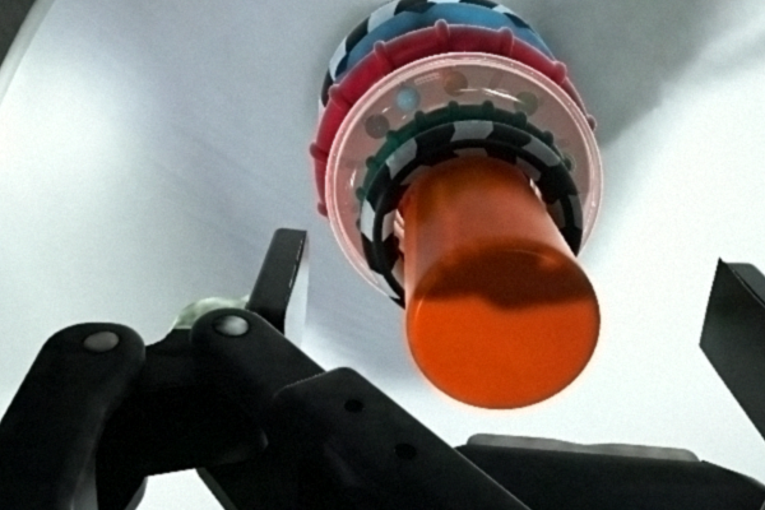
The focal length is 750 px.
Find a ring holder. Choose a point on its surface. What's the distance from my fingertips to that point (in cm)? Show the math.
Where the fingertips would meet: at (495, 256), depth: about 17.2 cm
Ring holder: at (476, 291), depth: about 15.2 cm
Ahead = object depth - fingertip depth = 15.2 - 17.2 = -2.0 cm
Right of the fingertips: about -0.8 cm
Down from the fingertips: about 0.4 cm
Total distance = sqrt(ahead^2 + right^2 + down^2) = sqrt((-2.0)^2 + (-0.8)^2 + 0.4^2) = 2.2 cm
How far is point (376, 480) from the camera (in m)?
0.08
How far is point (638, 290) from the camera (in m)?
0.36
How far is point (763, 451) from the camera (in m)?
0.39
